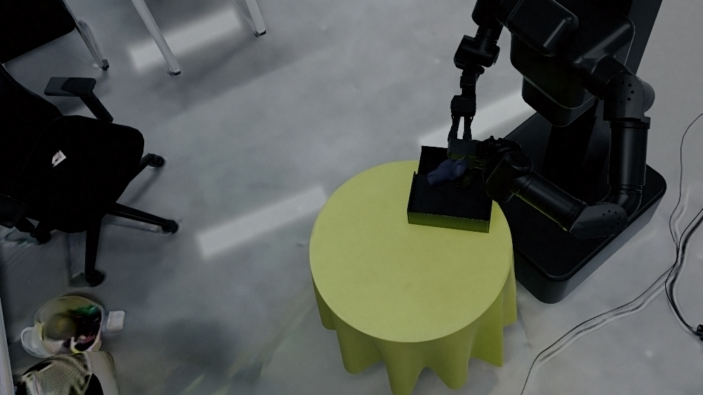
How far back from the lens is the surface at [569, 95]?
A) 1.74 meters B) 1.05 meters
A)
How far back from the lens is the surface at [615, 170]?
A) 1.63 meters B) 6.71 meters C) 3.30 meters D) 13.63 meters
A)
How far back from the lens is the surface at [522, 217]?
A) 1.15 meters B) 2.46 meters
B)
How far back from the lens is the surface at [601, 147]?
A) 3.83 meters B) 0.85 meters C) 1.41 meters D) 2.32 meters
D)
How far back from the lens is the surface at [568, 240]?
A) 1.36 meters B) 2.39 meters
B)
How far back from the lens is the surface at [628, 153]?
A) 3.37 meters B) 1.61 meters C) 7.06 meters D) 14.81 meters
B)
